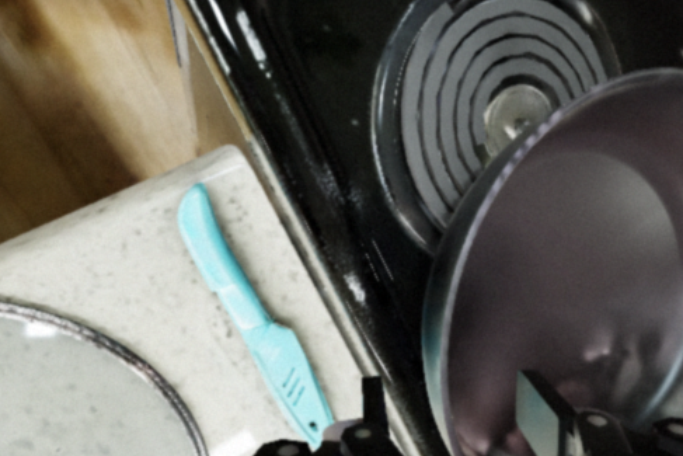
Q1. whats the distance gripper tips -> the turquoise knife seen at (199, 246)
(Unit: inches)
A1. 6.9 in

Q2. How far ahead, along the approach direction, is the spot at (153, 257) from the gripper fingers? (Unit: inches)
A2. 4.7 in

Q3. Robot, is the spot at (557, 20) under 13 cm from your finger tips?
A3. No

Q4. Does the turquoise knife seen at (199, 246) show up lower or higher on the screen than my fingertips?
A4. Higher

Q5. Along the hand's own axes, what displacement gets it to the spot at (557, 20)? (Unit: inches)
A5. Right: 3.4 in; up: 6.8 in; forward: 5.4 in

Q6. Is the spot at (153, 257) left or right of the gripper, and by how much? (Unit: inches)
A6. Left: 6.0 in

